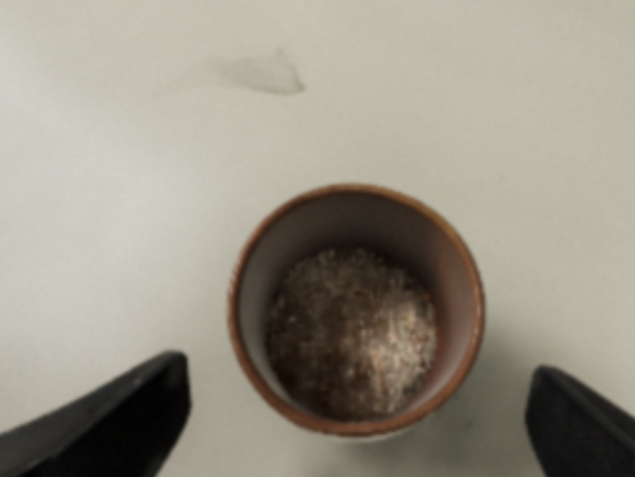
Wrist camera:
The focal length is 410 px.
The brown cup: how wide (centimetres)? Round it.
Answer:
6 cm
In this picture, how far from the camera is the brown cup (centimetres)? Round it.
Answer:
14 cm
